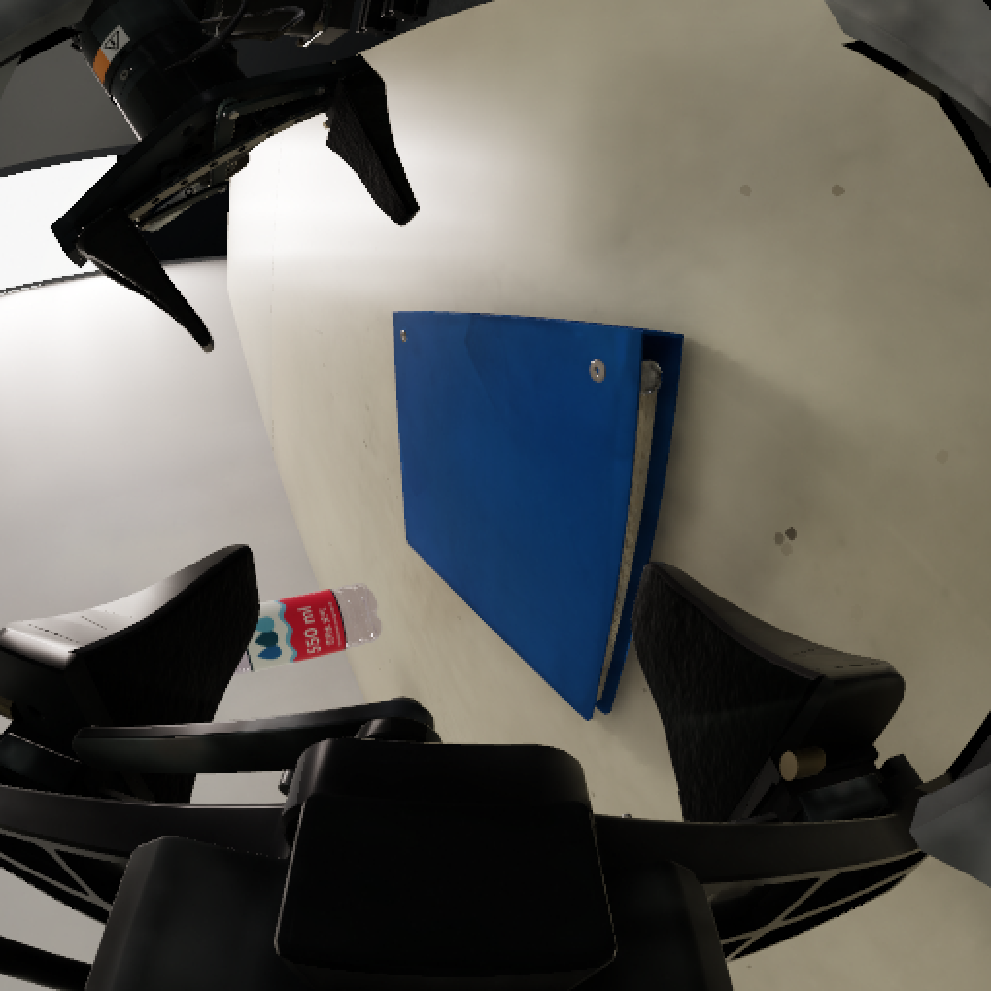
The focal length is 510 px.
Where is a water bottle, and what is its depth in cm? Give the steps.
Position in the image: (317, 626)
Edge pixels: (295, 596), (309, 658)
Span in pixels = √((309 − 295)² + (658 − 596)²) = 64 px
True span ≈ 5.9 cm
Distance = focal length × true span ÷ span in pixels = 510 × 5.9 ÷ 64 = 47.0 cm
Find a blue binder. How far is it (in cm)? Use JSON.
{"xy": [492, 506], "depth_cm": 22.6}
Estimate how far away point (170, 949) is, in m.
0.022
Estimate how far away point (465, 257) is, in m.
0.239
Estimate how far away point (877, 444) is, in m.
0.091
